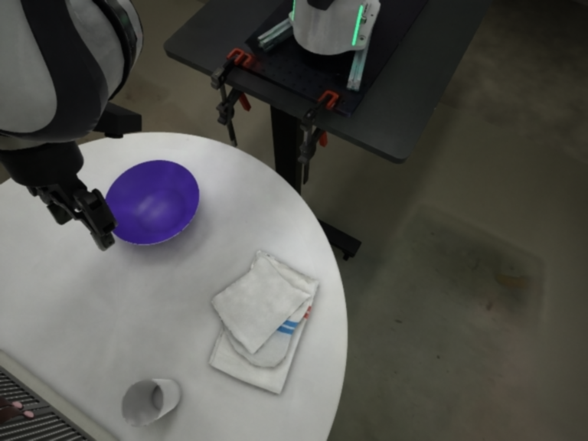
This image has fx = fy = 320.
In the depth comparison of the purple dish at pixel (146, 205) and the white towel at pixel (273, 306), the closer one is the white towel.
Measured from the camera, the closer of the white towels at pixel (259, 374) and the spot at (545, 432) is the white towels at pixel (259, 374).
In this photo, of the cup at pixel (142, 403) and the spot at (504, 391), the one closer to the camera is the cup at pixel (142, 403).
